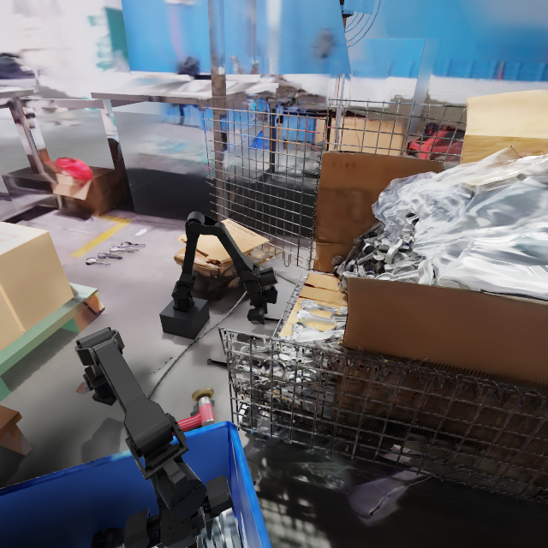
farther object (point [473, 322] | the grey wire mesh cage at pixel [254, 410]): the grey wire mesh cage at pixel [254, 410]
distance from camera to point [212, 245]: 153.7 centimetres
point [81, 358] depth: 66.5 centimetres
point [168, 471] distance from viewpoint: 52.8 centimetres
